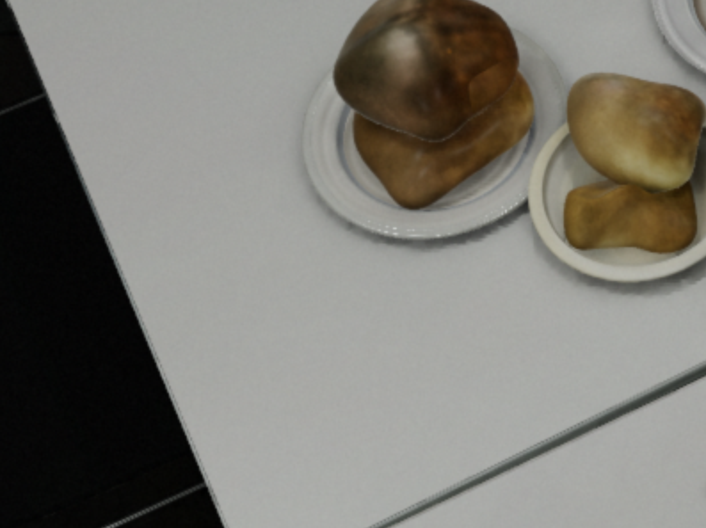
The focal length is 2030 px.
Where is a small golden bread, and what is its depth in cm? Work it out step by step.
Position in the image: (616, 136)
Opposite edges: (617, 184), (645, 80)
Size in pixels = √((645 - 617)² + (184 - 80)²) = 108 px
True size ≈ 7.1 cm
Depth = focal length · true size / size in pixels = 2030 · 7.1 / 108 = 133.5 cm
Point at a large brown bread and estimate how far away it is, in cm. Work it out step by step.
Position in the image: (447, 47)
Opposite edges: (353, 25), (498, 99)
Size in pixels = √((498 - 353)² + (99 - 25)²) = 163 px
True size ≈ 11.6 cm
Depth = focal length · true size / size in pixels = 2030 · 11.6 / 163 = 144.5 cm
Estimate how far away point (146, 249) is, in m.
1.42
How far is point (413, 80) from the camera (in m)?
1.35
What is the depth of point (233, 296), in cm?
138.9
